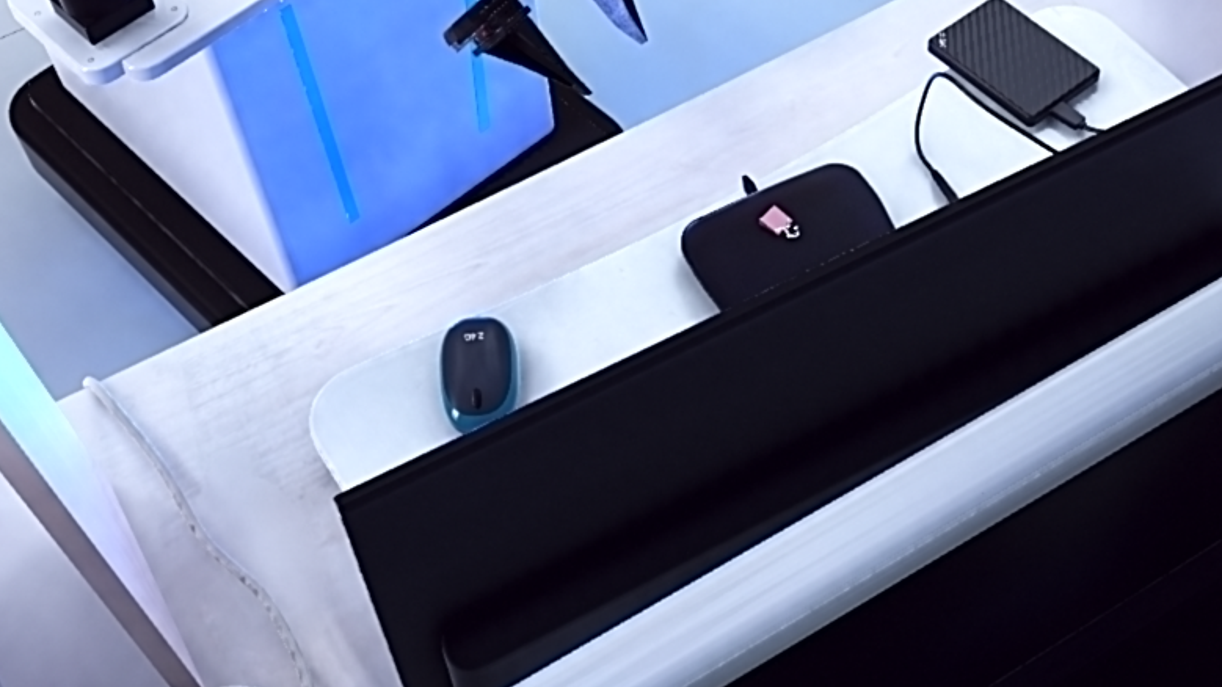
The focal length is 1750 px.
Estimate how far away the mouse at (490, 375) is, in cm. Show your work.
True size ≈ 5.5 cm
Edges: (439, 375), (518, 375)
Apparent size = 518 - 439 = 79 px
Distance = focal length · true size / apparent size = 1750 · 5.5 / 79 = 121.8 cm
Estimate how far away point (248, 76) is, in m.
1.791
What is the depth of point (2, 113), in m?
2.508
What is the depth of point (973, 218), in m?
0.805
